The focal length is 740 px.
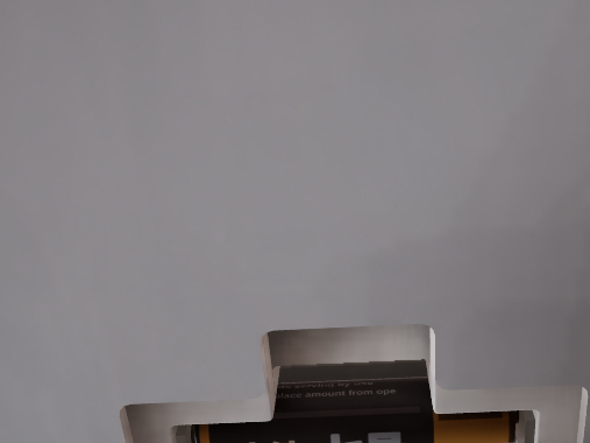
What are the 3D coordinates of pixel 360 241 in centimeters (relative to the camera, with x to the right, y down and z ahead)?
(0.7, 0.2, 8.2)

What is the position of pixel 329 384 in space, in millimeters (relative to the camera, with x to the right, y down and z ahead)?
(5, 23, 103)

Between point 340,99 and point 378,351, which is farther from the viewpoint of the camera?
point 378,351

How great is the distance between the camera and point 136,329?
89mm

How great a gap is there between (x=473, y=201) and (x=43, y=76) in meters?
0.046

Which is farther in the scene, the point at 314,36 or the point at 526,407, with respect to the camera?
the point at 526,407

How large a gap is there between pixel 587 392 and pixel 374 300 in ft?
0.099

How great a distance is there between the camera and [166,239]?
0.275ft

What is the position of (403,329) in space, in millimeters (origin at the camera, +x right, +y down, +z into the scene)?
(14, 14, 95)

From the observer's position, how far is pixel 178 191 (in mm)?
81

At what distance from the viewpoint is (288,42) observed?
73 mm

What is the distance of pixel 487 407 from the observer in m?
0.094

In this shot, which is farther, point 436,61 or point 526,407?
point 526,407

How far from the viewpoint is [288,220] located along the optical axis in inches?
3.22

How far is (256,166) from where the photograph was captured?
3.12 inches

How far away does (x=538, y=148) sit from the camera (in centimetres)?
7.6

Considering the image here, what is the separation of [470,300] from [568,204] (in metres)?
0.016

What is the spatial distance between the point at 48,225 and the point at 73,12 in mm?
24

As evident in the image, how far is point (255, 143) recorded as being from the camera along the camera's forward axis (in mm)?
78

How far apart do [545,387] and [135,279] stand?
5.3 centimetres

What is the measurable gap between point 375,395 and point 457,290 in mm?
24
